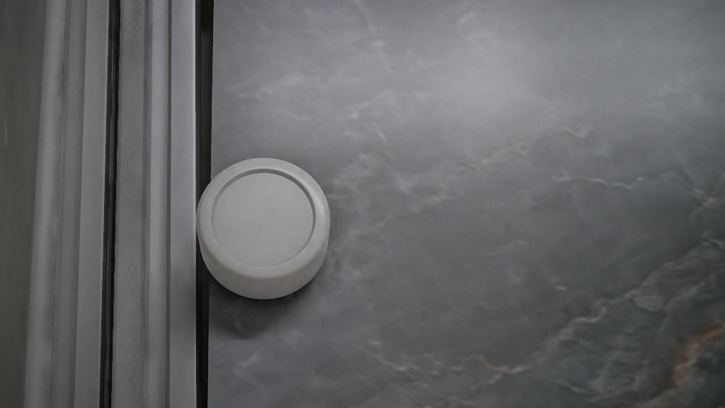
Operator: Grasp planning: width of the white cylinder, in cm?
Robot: 4.5 cm
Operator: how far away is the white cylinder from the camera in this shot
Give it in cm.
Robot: 39.9 cm
